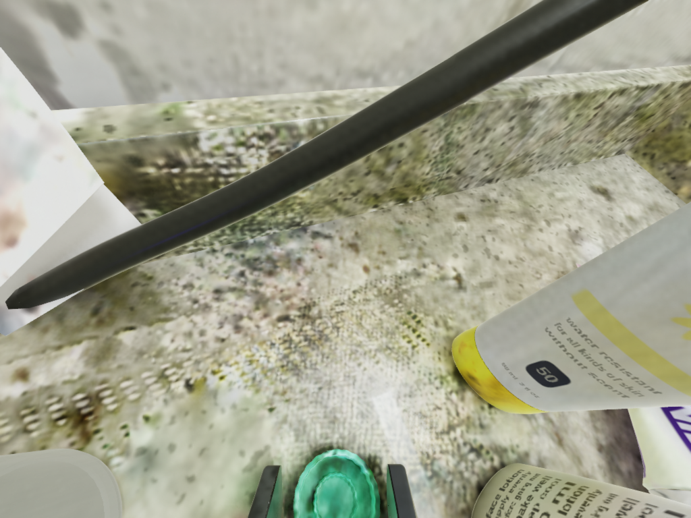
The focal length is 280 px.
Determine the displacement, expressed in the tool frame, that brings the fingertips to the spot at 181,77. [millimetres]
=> Left 62 mm; up 166 mm; forward 17 mm
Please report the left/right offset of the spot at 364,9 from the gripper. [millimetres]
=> Right 12 mm
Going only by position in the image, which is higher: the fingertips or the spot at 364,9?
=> The spot at 364,9
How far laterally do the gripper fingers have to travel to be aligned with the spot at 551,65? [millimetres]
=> Right 137 mm
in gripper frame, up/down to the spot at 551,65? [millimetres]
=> Up 209 mm
